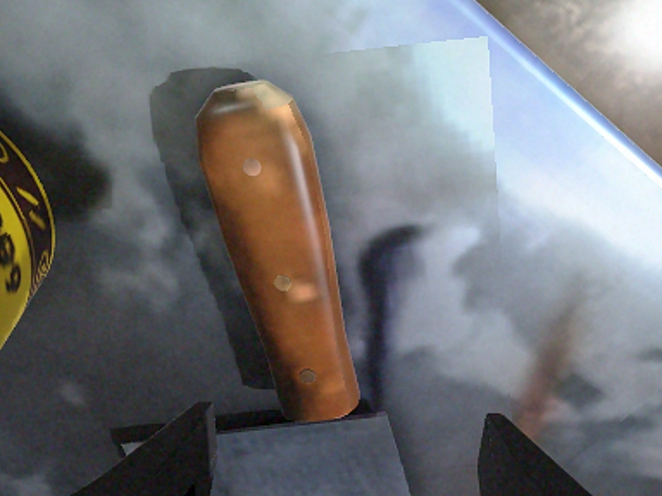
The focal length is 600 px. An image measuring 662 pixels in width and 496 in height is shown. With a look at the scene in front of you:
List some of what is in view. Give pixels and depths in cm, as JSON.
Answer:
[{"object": "cleaver", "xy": [342, 457], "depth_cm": 23.3}]

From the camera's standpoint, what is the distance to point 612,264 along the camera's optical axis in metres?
0.200

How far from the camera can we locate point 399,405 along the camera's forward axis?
231 millimetres

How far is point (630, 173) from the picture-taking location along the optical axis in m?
0.186

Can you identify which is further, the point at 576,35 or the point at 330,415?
the point at 576,35

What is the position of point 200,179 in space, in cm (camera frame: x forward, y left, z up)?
(19.4, 4.1, 2.2)

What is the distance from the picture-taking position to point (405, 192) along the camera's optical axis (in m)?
0.192

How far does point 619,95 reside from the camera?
96.8cm

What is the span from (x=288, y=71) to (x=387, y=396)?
0.126 meters

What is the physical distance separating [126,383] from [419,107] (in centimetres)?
14.8

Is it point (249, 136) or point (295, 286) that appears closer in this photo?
point (249, 136)

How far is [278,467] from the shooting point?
0.777ft

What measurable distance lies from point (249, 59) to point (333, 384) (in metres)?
0.108

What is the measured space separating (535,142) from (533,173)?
10 mm

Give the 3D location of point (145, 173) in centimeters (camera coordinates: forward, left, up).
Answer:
(19.4, 5.8, 2.4)

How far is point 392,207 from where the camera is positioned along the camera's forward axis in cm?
19.5

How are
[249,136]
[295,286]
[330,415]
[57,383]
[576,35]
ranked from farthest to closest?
[576,35] → [57,383] → [330,415] → [295,286] → [249,136]

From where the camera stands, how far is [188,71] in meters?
0.179
